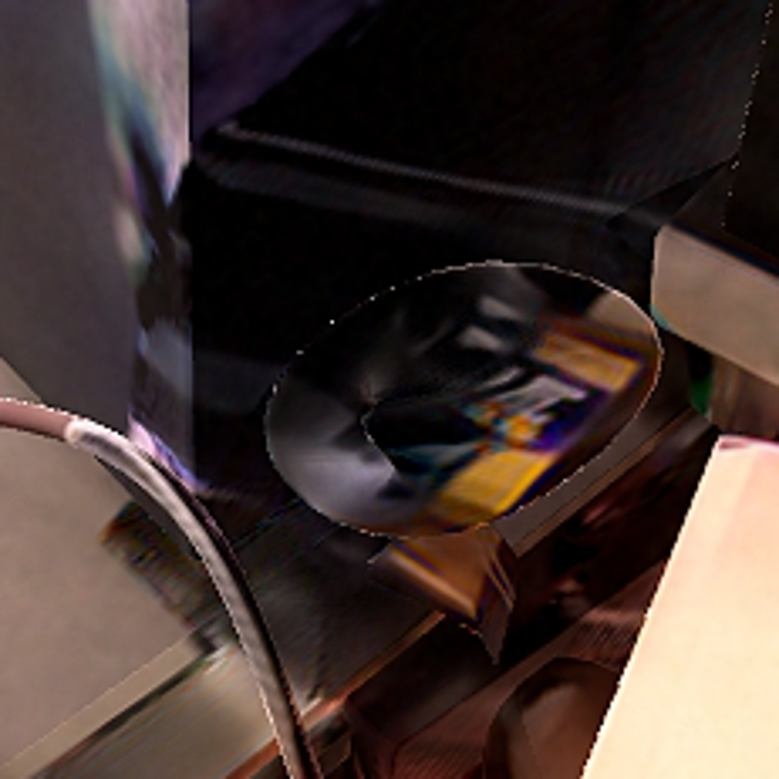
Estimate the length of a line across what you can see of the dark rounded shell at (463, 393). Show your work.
Actual size ≈ 9.3 cm
Opposite edges: (400, 283), (528, 505)
Size in the image = sqrt((528 - 400)^2 + (505 - 283)^2) = 256 px
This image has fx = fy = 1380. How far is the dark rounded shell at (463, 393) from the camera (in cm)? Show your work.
Depth = focal length * actual size / size in the image = 1380 * 9.3 / 256 = 50.1 cm
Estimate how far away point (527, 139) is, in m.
0.56
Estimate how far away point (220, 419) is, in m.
0.51
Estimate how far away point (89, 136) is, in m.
0.47
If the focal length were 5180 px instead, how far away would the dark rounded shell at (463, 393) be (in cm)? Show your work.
Depth = focal length * actual size / size in the image = 5180 * 9.3 / 256 = 188.2 cm
